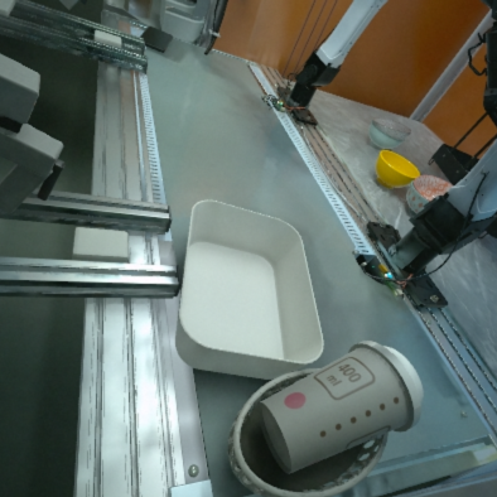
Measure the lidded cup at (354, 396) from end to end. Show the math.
True size ≈ 14.6 cm
Edges: (262, 431), (417, 373)
Size in the image = √((417 − 262)² + (431 − 373)²) = 165 px
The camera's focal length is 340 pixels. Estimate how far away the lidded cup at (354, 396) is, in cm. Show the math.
Distance from the camera = focal length × true size / size in the image = 340 × 14.6 / 165 = 30.1 cm
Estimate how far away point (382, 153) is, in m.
0.866
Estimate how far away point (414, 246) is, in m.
0.591
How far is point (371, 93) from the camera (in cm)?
141.0
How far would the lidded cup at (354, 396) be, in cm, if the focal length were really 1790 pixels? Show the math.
Distance from the camera = focal length × true size / size in the image = 1790 × 14.6 / 165 = 158.4 cm
